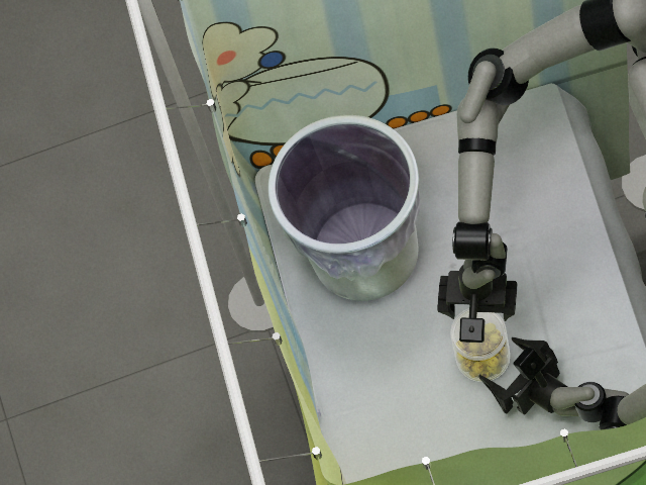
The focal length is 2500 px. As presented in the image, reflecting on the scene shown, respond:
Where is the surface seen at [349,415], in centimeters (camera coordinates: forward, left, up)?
(453.1, -4.8, -31.3)

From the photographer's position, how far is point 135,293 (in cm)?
551.4

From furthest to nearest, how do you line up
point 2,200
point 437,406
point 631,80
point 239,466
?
point 2,200 > point 239,466 > point 437,406 > point 631,80

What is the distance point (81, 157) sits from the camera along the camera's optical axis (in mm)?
5676

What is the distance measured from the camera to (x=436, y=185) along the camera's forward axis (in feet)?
15.43

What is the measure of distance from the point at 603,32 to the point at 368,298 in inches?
29.78

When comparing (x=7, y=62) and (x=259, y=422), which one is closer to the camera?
(x=259, y=422)

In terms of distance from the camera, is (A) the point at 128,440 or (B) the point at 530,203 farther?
(A) the point at 128,440

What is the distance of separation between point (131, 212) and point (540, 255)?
129.1cm

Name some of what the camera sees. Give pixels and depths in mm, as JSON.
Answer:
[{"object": "clear plastic popcorn jar", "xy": [491, 367], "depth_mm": 4464}, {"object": "white ring", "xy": [302, 239], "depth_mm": 4357}]

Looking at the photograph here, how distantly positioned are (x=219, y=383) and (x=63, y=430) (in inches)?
13.88

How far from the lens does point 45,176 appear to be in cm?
566.7

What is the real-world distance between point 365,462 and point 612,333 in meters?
0.50

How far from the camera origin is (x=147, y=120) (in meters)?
5.69

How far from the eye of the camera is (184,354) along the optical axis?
17.840 ft

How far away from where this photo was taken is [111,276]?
5.54m

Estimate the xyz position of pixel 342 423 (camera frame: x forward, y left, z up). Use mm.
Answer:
(4526, -36, -327)

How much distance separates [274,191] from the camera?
4.41 m
